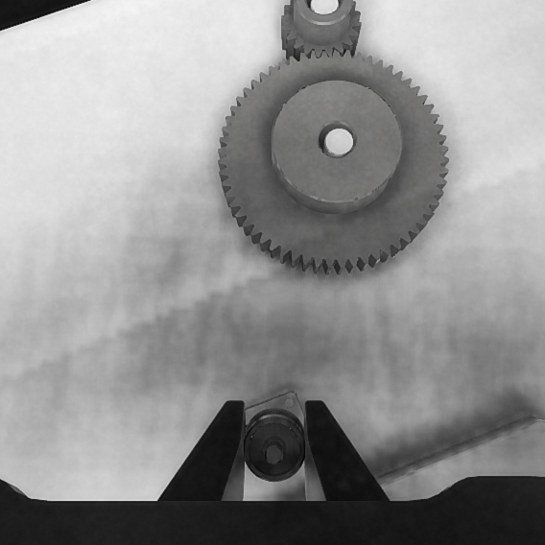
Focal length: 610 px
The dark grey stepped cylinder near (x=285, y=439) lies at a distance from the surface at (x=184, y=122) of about 97 mm.
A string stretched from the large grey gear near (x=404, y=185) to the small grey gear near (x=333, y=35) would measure 46 mm.
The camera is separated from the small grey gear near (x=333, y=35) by 166 mm.
